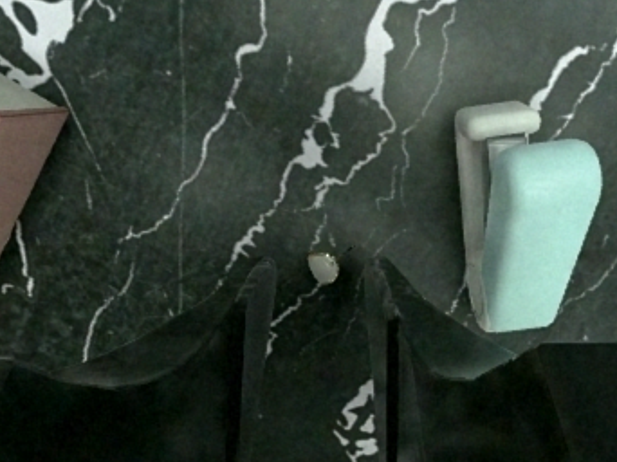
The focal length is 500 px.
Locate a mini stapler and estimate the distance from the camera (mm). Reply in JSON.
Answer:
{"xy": [520, 260], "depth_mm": 120}

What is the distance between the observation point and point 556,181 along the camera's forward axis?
4.07 inches

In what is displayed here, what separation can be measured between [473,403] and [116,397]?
0.116 feet

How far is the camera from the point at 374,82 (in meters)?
0.152

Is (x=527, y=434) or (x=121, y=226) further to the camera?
(x=121, y=226)

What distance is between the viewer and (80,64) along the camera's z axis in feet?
0.512

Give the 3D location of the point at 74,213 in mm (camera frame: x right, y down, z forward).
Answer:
(-75, -6, 170)

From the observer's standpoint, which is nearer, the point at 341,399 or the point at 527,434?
the point at 527,434

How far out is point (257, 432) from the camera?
0.188 metres

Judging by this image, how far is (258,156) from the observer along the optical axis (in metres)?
0.160

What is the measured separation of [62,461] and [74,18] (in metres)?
0.145

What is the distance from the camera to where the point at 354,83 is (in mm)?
152

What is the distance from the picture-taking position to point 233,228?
167 mm

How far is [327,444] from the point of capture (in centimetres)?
18.8

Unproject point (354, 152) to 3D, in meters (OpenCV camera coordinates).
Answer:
(0.015, -0.025, 0.158)

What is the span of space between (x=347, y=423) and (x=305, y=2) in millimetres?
143

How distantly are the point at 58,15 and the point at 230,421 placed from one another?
127 mm
